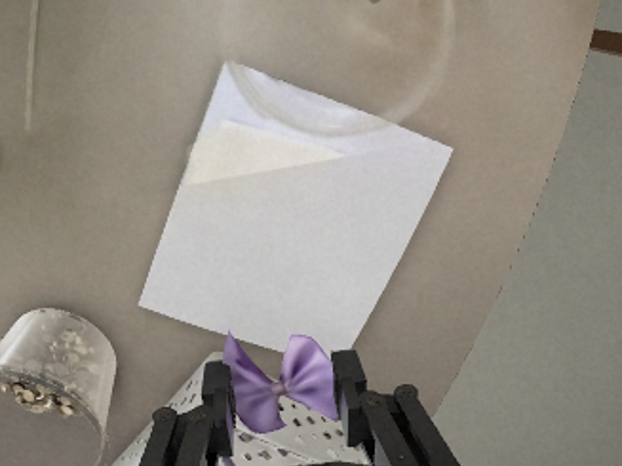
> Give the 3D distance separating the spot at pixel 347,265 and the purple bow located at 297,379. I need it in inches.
5.2 inches
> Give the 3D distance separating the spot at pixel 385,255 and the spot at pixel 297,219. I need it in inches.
2.2 inches
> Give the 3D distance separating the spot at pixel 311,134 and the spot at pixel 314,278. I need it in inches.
3.4 inches
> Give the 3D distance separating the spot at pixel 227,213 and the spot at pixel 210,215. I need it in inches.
0.4 inches
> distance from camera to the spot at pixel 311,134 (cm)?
26.2 centimetres
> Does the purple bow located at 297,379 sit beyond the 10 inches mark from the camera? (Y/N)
N
